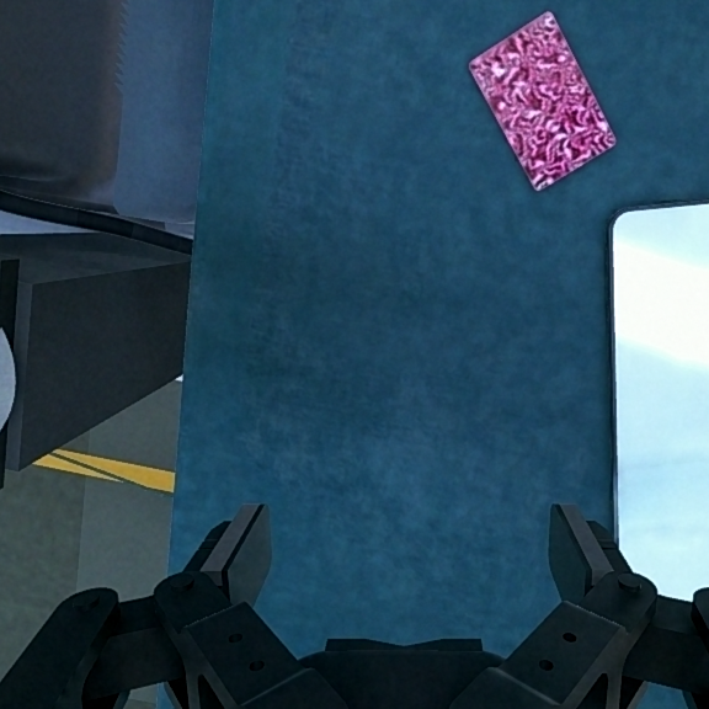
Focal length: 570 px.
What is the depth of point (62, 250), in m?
0.529
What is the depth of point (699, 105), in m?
0.351
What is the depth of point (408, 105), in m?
0.355
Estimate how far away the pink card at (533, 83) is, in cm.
33.9
